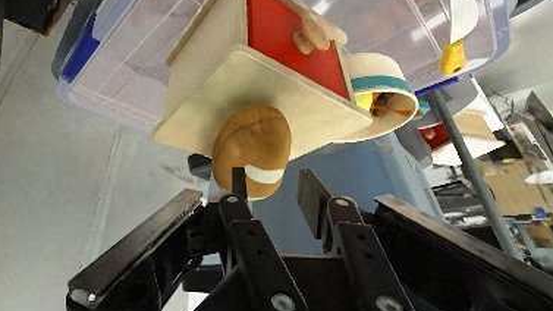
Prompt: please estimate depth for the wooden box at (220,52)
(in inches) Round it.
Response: 7

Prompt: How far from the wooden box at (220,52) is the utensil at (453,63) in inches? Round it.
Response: 11

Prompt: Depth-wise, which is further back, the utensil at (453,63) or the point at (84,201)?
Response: point at (84,201)

